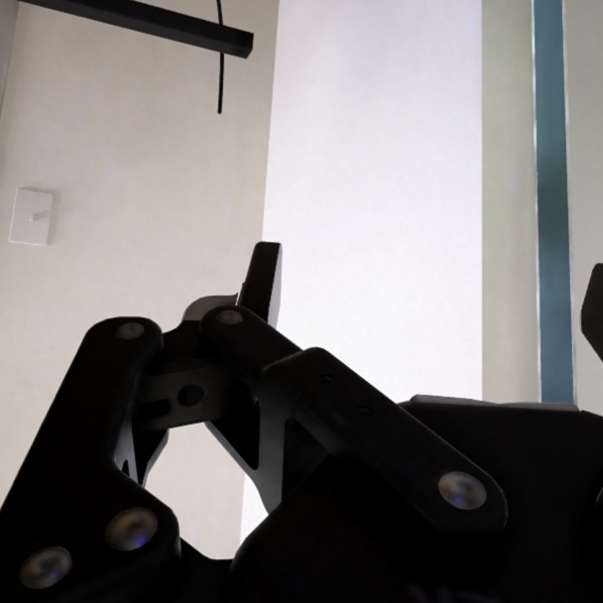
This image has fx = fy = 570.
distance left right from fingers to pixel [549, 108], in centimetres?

Around 3.3 cm to the right.

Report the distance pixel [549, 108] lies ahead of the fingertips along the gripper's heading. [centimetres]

Pixel [549, 108]: 0.9 cm.

